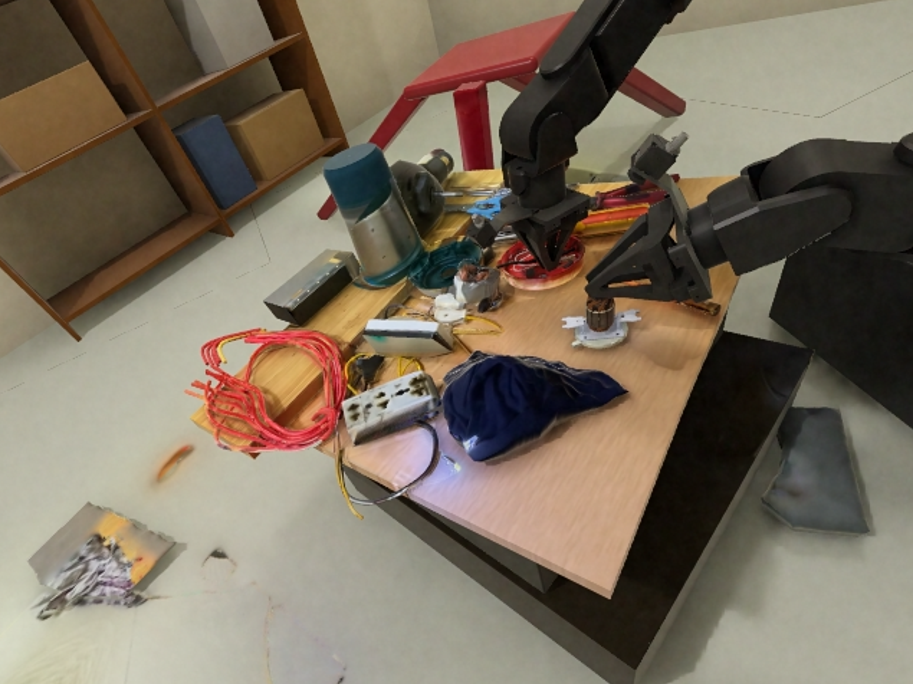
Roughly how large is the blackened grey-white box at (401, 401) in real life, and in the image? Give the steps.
Real size ≈ 11.0 cm
Edges: (346, 424), (436, 388)
Apparent size = √((436 - 346)² + (424 - 388)²) = 97 px
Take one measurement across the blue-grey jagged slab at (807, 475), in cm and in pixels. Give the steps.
Real size ≈ 10.9 cm
Edges: (769, 485), (852, 465)
Apparent size = √((852 - 769)² + (485 - 465)²) = 85 px
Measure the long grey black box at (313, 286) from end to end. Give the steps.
Real size ≈ 16.4 cm
Edges: (276, 318), (354, 254)
Apparent size = √((354 - 276)² + (318 - 254)²) = 101 px
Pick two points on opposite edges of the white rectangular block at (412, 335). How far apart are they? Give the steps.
Real size ≈ 11.6 cm
Edges: (362, 335), (449, 335)
Apparent size = 449 - 362 = 87 px
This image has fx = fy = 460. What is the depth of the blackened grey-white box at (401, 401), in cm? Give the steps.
Depth = focal length · real size / apparent size = 460 · 11.0 / 97 = 52.2 cm
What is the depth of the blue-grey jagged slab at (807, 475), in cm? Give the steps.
Depth = focal length · real size / apparent size = 460 · 10.9 / 85 = 59.0 cm
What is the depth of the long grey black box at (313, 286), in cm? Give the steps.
Depth = focal length · real size / apparent size = 460 · 16.4 / 101 = 74.7 cm
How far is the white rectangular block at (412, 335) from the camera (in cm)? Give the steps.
Depth = focal length · real size / apparent size = 460 · 11.6 / 87 = 61.3 cm
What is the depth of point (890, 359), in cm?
63.3
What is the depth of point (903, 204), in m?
0.327
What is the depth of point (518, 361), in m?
0.454
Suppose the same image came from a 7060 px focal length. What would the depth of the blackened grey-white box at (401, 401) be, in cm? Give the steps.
Depth = focal length · real size / apparent size = 7060 · 11.0 / 97 = 800.6 cm
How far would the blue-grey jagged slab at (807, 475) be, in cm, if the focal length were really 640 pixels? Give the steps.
Depth = focal length · real size / apparent size = 640 · 10.9 / 85 = 82.1 cm
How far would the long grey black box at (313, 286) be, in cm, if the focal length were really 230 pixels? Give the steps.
Depth = focal length · real size / apparent size = 230 · 16.4 / 101 = 37.3 cm
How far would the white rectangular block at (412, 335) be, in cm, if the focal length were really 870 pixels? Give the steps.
Depth = focal length · real size / apparent size = 870 · 11.6 / 87 = 116.0 cm
